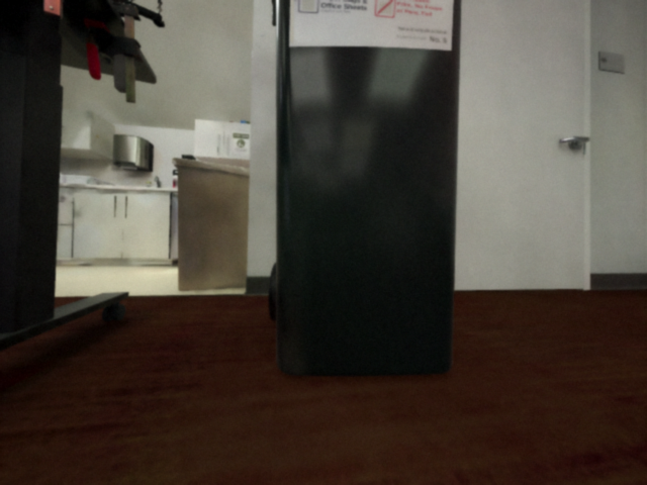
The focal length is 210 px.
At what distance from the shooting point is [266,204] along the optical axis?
1.062 m

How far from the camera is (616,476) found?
0.231 metres

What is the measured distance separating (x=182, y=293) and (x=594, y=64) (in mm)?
2818

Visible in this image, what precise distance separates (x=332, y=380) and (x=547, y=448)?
0.965ft

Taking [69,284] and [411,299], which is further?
[69,284]

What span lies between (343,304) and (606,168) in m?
2.089

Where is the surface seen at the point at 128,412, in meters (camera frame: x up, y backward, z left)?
(-0.251, -0.308, 0.287)

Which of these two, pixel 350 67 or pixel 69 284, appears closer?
pixel 350 67

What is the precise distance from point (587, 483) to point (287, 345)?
0.395m

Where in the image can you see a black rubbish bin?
(349, 250)

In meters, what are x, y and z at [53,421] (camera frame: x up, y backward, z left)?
(-0.249, -0.290, 0.376)

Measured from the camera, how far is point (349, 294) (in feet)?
1.280

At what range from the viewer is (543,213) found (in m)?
1.254

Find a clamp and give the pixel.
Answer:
(121,71)

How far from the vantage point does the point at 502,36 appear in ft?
4.041

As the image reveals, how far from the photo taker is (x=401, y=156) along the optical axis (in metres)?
0.394

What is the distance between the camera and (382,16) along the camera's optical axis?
392 mm

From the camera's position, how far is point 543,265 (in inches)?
49.24

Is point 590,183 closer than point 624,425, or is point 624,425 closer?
point 624,425
